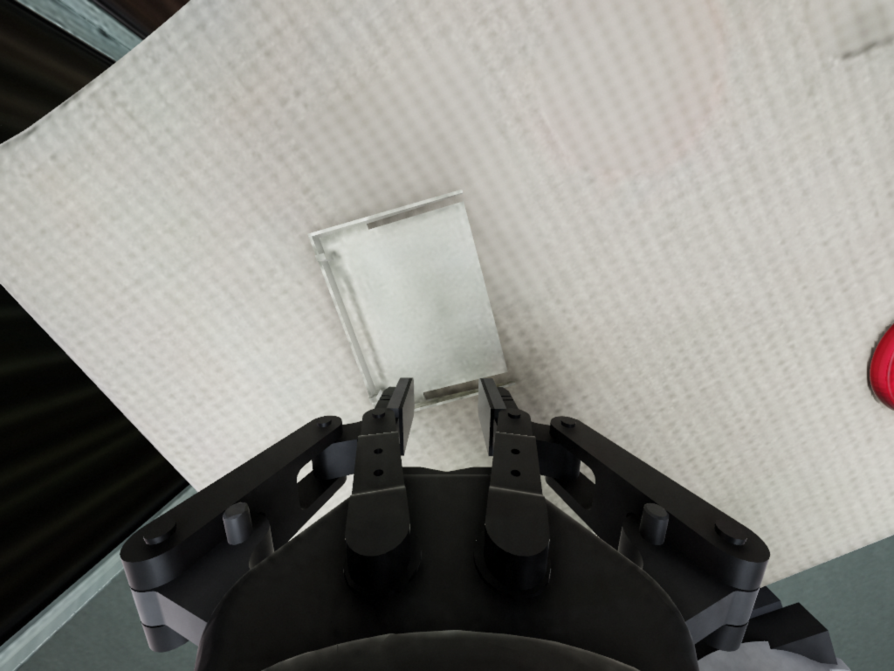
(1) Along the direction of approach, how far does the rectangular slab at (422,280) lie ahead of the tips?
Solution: 2.8 in
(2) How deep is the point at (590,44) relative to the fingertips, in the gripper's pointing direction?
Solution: 2.9 in
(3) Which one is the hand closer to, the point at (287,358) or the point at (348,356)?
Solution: The point at (348,356)
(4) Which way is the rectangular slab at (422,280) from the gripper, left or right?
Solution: Left
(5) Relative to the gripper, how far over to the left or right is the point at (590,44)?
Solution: Right: 3.4 in
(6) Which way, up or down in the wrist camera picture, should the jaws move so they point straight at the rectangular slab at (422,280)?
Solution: Up
